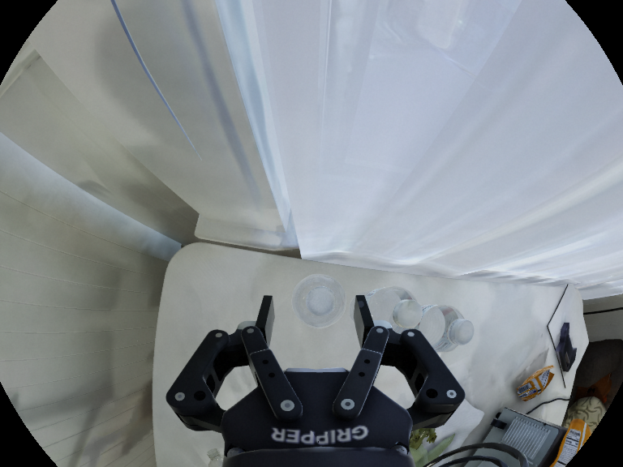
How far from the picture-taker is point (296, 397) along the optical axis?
3.27 inches

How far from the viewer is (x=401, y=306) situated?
0.215m

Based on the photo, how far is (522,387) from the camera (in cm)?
30.8

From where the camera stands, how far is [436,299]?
0.402 meters

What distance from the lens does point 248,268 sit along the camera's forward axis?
1.371ft

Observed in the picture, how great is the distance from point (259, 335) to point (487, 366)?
1.725ft

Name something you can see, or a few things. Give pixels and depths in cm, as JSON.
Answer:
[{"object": "white board", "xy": [569, 305], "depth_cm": 37.6}, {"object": "black plastic bracket", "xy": [564, 324], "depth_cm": 35.4}]

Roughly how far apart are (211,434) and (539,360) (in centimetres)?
79.4

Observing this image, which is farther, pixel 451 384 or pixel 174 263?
pixel 174 263

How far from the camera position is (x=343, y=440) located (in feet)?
0.220

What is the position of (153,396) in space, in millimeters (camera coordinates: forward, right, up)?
(339, -332, -342)

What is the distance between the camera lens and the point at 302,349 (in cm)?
38.0

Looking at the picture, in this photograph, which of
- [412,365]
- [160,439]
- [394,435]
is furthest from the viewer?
[160,439]

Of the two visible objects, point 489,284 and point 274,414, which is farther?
point 489,284

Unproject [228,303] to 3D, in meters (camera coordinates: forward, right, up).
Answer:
(0.400, -0.151, -0.127)

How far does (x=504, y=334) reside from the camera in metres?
0.375

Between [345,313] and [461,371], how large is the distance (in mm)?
289

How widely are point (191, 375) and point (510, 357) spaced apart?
24.56 inches
